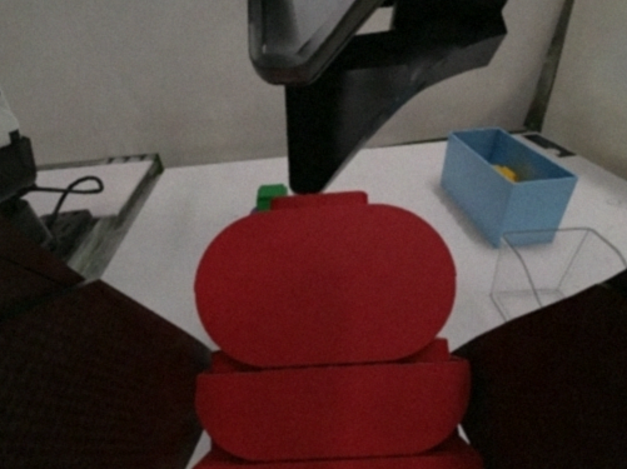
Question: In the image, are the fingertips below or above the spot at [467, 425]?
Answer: above

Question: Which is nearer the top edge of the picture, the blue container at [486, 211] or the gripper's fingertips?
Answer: the blue container at [486, 211]

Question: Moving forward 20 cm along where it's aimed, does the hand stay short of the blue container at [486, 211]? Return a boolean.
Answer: true

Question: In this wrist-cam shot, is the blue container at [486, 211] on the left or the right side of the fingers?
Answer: right

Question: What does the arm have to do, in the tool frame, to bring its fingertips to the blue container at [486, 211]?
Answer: 19.1 cm right, 1.9 cm down, 31.7 cm forward

